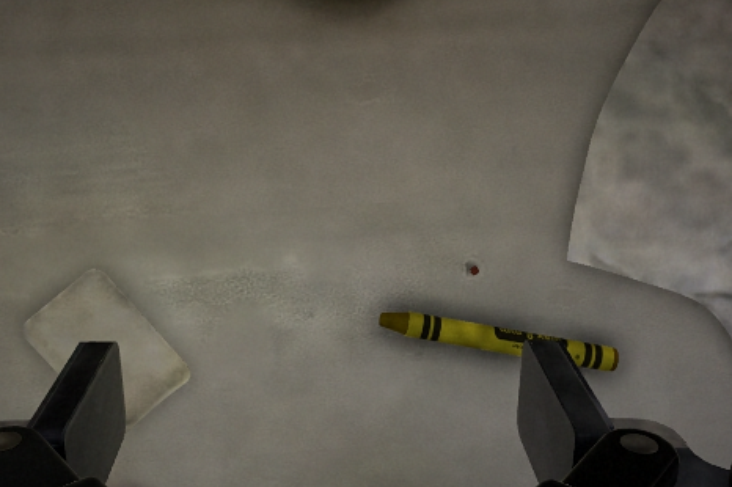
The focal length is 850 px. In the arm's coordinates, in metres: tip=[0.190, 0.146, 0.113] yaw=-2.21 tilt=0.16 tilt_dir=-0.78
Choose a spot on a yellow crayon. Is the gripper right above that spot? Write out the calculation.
Yellow crayon: pixel (592, 354)
Going straight down, the gripper lands at: (317, 253)
Gap right in the image ≈ 0.100 m
Gap up in the image ≈ -0.037 m
Image right, in the arm's axes = (cos(yaw), sin(yaw)) = (cos(-2.21), sin(-2.21)) = (-0.597, -0.803)
Image up, in the arm's axes = (-sin(yaw), cos(yaw)) = (0.803, -0.597)
Move = gap right * image right + gap up * image up = 0.100 * (-0.597, -0.803) + (-0.037) * (0.803, -0.597) = (-0.089, -0.058) m
New position = tip + move = (0.190, 0.146) + (-0.089, -0.058) = (0.101, 0.088) m
Distance to move = sqrt((-0.089)^2 + (-0.058)^2) = 0.106 m
Lined up (within 0.02 m)? 0.106 >= 0.02, so no
